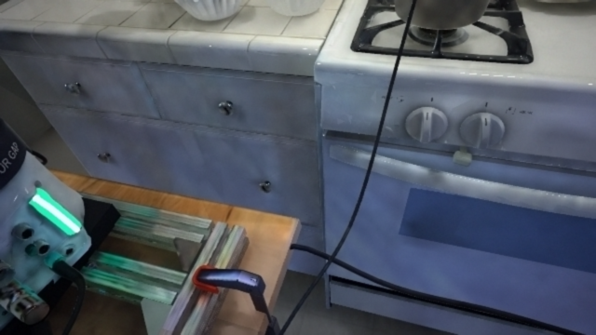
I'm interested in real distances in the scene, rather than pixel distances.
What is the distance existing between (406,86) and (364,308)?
75.4 centimetres

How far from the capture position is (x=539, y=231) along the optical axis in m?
0.626

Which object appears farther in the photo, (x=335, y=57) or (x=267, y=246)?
(x=335, y=57)

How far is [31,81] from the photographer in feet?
2.762

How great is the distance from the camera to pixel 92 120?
2.889 ft

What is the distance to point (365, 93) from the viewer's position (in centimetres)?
54.0

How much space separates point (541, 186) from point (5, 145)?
2.315 feet

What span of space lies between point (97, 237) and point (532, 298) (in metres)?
0.850

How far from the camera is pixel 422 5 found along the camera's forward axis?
50.8 centimetres

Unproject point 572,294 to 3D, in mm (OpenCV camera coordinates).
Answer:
(559, 259, 723)

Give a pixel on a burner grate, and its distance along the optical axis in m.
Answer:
(514, 21), 0.565 m

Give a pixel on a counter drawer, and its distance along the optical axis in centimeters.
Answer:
(283, 96), 65.5 centimeters

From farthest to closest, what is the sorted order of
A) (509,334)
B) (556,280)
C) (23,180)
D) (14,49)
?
(509,334), (14,49), (556,280), (23,180)

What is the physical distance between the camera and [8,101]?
1.790 metres

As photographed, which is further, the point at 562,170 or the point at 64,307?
the point at 562,170

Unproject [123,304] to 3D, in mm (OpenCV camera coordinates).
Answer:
(-209, 164, 423)

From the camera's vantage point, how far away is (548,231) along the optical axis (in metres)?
0.620

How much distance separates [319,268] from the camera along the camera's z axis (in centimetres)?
110.8

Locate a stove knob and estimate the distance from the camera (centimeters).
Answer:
(474,130), 50.5 centimeters

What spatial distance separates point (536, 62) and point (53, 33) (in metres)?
0.846
